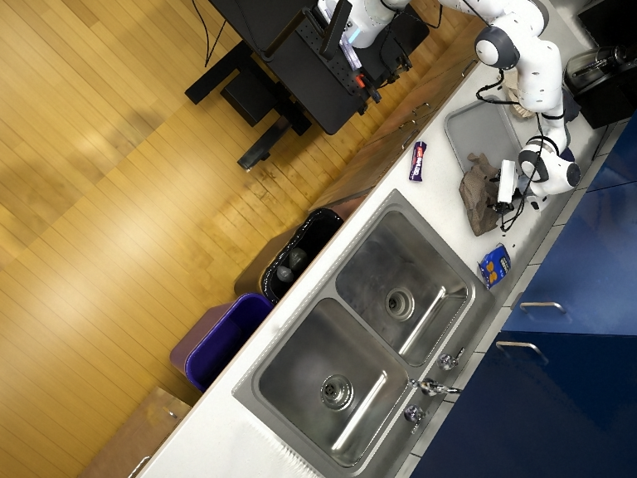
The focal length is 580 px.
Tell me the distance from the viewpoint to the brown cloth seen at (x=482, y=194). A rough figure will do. 6 ft
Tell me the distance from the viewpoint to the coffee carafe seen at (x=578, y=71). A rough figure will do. 7 ft
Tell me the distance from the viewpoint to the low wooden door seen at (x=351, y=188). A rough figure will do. 8 ft
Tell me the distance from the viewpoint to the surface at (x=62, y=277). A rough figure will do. 7 ft
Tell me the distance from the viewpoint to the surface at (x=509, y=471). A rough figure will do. 3 ft
